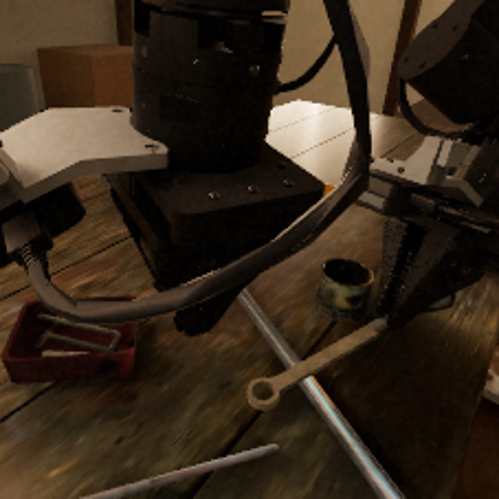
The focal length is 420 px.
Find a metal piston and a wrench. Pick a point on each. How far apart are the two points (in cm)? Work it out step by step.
Metal piston: at (352, 275), depth ≈ 47.0 cm
Wrench: at (302, 372), depth ≈ 29.2 cm
Offset in the image plane ≈ 10.1 cm
Depth offset = 47.0 − 29.2 = 17.8 cm
Straight-line distance = √(offset in the image plane² + depth offset²) = √(10.1² + 17.8²) = 20.5 cm
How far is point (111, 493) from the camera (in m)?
0.268
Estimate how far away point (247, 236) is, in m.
0.156
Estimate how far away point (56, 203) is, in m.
0.155
